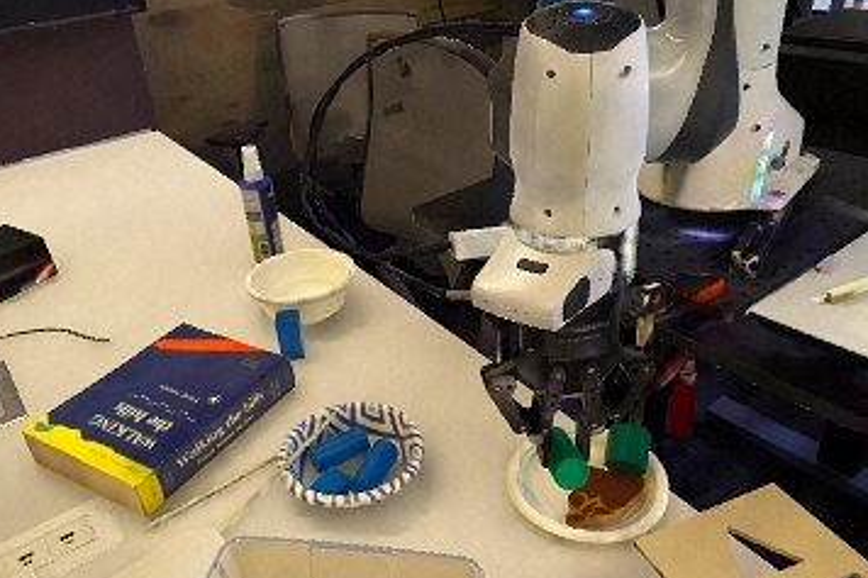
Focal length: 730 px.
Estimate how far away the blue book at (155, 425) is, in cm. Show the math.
Actual size ≈ 25.2 cm
Endpoints: (73, 480), (267, 351)
Size in pixels = √((267 − 73)² + (480 − 351)²) = 233 px
Distance = focal length × actual size ÷ size in pixels = 730 × 25.2 ÷ 233 = 79.0 cm
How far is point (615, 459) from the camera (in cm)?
69.7
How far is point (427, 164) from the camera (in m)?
1.396
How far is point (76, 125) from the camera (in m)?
1.794
